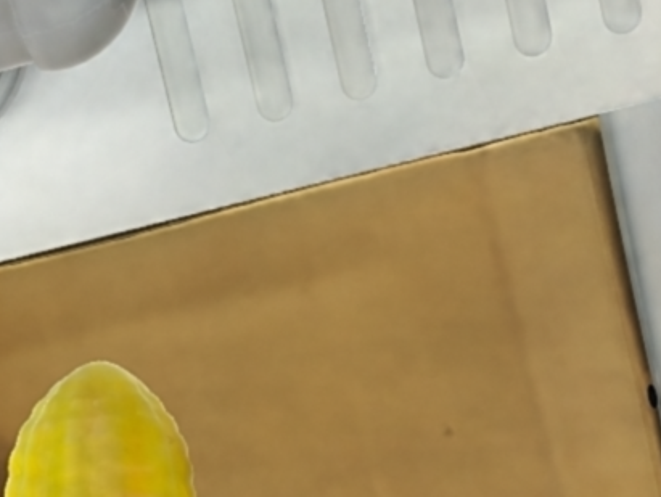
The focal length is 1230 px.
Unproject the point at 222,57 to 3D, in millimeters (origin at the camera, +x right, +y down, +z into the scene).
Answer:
(-23, -41, 268)

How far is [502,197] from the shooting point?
36.4 centimetres

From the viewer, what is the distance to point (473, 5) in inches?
10.61

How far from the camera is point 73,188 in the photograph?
268 millimetres

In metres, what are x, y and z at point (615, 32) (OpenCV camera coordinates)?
(0.058, -0.044, 0.271)

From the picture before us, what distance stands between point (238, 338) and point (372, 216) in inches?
2.07

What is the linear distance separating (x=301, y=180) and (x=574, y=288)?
12.0 centimetres

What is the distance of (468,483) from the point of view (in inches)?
14.33

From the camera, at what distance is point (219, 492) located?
0.36 metres

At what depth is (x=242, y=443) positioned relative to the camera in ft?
1.19

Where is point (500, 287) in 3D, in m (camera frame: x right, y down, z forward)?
(0.048, 0.012, 0.365)

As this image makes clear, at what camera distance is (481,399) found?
0.36 metres

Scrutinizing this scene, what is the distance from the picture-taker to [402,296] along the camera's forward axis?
364 millimetres

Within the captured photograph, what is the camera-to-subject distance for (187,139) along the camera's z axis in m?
0.27
